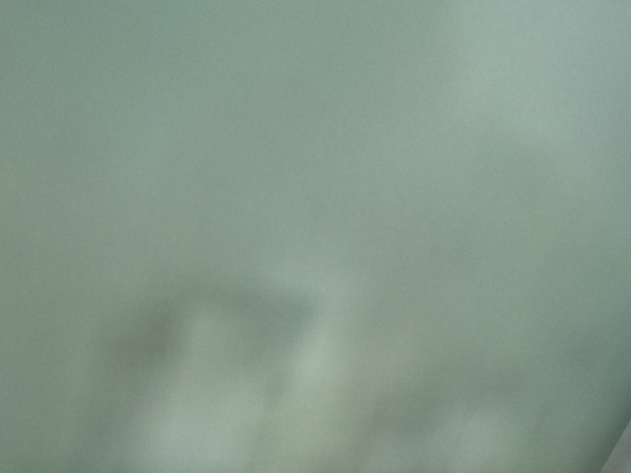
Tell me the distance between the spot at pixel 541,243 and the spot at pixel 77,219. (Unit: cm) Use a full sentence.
In the real scene, the spot at pixel 541,243 and the spot at pixel 77,219 are separated by 16.0 cm, point to point.

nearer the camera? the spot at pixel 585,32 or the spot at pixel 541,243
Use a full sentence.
The nearer to the camera, of the spot at pixel 585,32 and the spot at pixel 541,243, is the spot at pixel 585,32.

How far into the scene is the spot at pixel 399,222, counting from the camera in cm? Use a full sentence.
The distance from the camera to the spot at pixel 399,222 is 11.2 cm.

